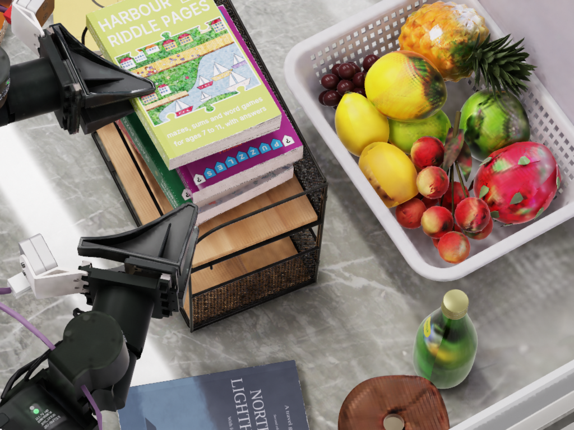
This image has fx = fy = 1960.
The camera's distance to the green glass bottle at 436,350 comes out to 2.15 metres.
In camera coordinates, the light green book at 217,84 has a depth of 2.04 metres.
The large yellow fruit at 407,88 sits 2.26 metres from the camera.
A string stretched from the large yellow fruit at 407,88 to the red dragon fruit at 523,169 would measure 0.16 metres.
From the lens, the red dragon fruit at 523,169 is about 2.26 metres away.
The depth of the orange pineapple at 429,33 is 2.30 metres.
Along the camera's viewing axis, the spot at pixel 106,332 is 1.78 metres out.
The scene depth at the spot at pixel 569,217 is 2.22 metres.
